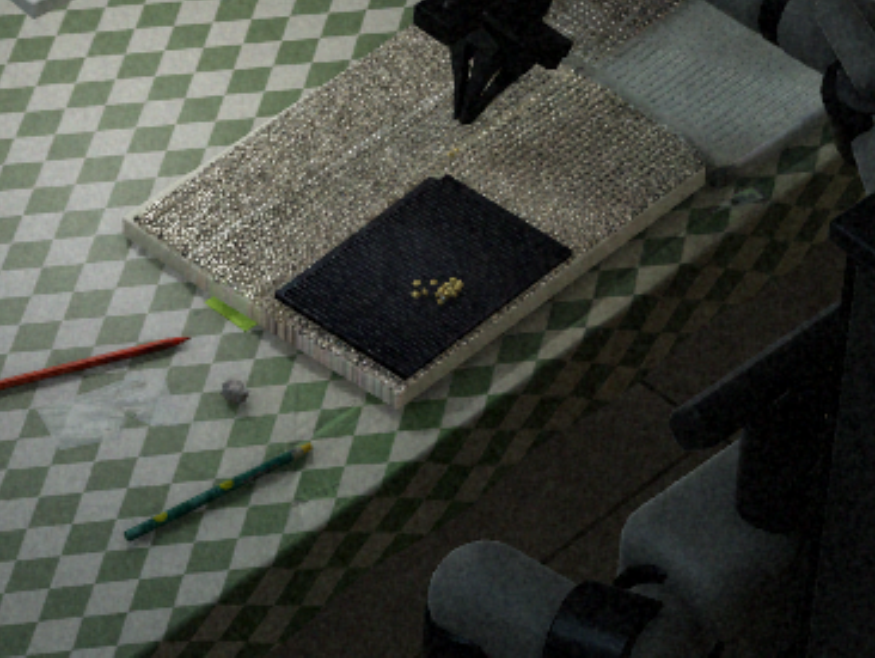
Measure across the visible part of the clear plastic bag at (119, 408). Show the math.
Real size ≈ 10.1 cm
Edge pixels: (45, 426), (172, 396)
Size in the image = √((172 - 45)² + (426 - 396)²) = 130 px
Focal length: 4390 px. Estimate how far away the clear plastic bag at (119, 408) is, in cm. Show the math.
Depth = focal length · real size / size in the image = 4390 · 10.1 / 130 = 341.1 cm
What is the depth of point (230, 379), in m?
3.447
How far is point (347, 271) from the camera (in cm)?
353.3
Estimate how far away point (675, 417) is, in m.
3.099
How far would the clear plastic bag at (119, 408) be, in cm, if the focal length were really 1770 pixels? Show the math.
Depth = focal length · real size / size in the image = 1770 · 10.1 / 130 = 137.5 cm
